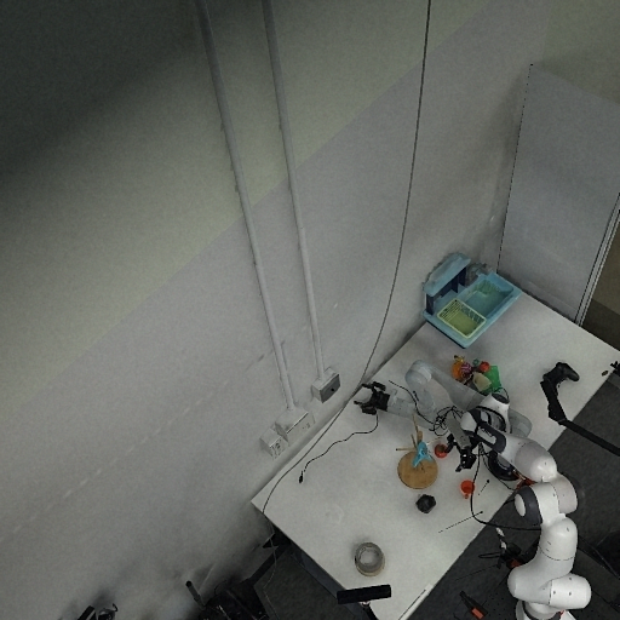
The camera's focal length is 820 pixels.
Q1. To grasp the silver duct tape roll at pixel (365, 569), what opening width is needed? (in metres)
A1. 0.10 meters

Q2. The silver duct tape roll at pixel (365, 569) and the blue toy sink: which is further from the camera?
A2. The blue toy sink

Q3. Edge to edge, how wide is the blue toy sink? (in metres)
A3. 0.35 meters

